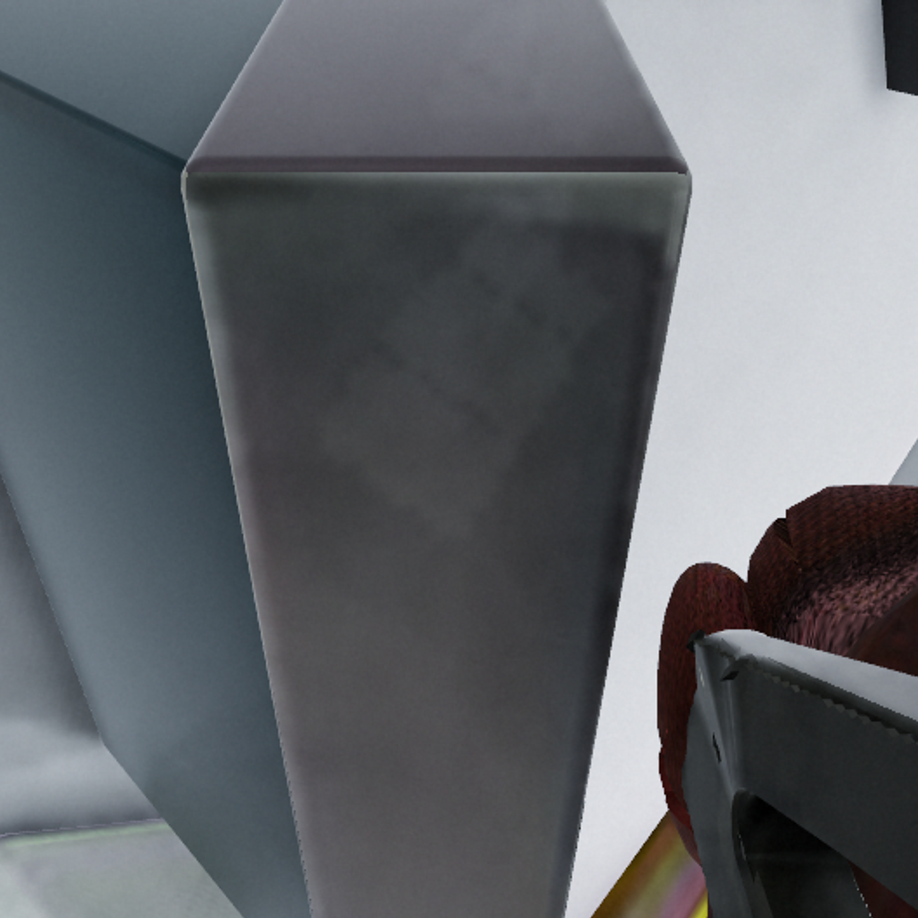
Q1. What is the forward (approach-axis) distance from the jaw tips to the surface at (835, 339) in cm? Roughly is fine.
A1. About 34 centimeters.

Q2. What is the forward (approach-axis) distance from the jaw tips to the surface at (828, 324) in cm? Roughly is fine.
A2. About 33 centimeters.

Q3. Compute the lateral displacement of the surface at (828, 324) from the center of the fingertips. In cm, please. Roughly is fine.
A3. My estimate is 17 centimeters right.

Q4. Side offset from my fingertips to the surface at (835, 339) in cm? Roughly is fine.
A4. It comes to 18 centimeters right.

